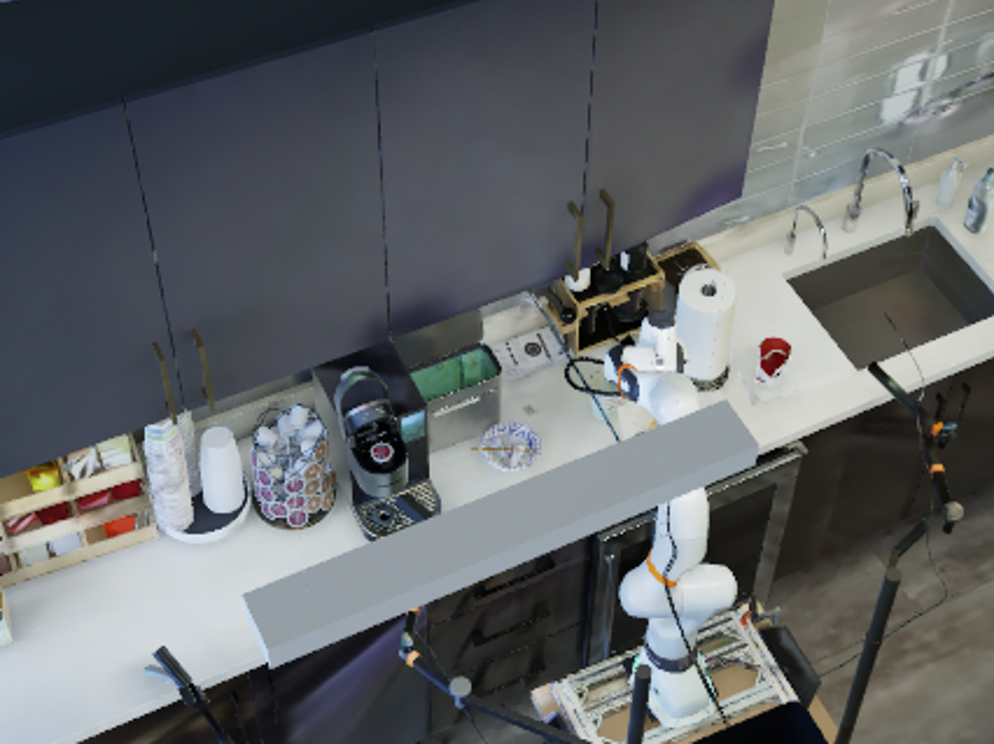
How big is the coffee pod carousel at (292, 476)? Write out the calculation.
Real size ≈ 29.1 cm
Edges: (289, 408), (296, 529)
Size in pixels = sqrt((296 - 289)^2 + (529 - 408)^2) = 121 px
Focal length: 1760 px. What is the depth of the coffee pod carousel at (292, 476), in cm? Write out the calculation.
Distance = focal length * real size / size in pixels = 1760 * 29.1 / 121 = 423.3 cm
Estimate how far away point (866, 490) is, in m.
5.000
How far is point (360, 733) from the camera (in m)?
4.536
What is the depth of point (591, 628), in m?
4.654
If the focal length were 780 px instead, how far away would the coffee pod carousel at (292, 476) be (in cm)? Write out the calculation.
Distance = focal length * real size / size in pixels = 780 * 29.1 / 121 = 187.6 cm
